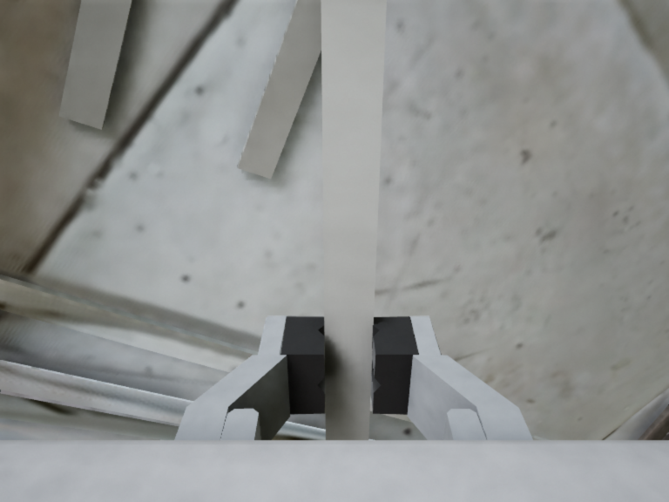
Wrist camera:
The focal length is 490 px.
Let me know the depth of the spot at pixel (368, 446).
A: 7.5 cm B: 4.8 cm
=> A
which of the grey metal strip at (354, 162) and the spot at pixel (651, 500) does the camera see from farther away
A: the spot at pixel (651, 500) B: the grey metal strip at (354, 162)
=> B
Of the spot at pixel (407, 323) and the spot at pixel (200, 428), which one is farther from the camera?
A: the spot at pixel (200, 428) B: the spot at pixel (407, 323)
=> B
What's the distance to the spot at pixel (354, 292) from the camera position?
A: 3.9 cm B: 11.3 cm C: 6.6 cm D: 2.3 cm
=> B
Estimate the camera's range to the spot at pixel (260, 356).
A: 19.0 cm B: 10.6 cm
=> B
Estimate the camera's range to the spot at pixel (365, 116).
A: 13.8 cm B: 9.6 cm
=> B
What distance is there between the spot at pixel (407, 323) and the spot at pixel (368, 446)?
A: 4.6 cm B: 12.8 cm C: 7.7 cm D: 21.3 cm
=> A
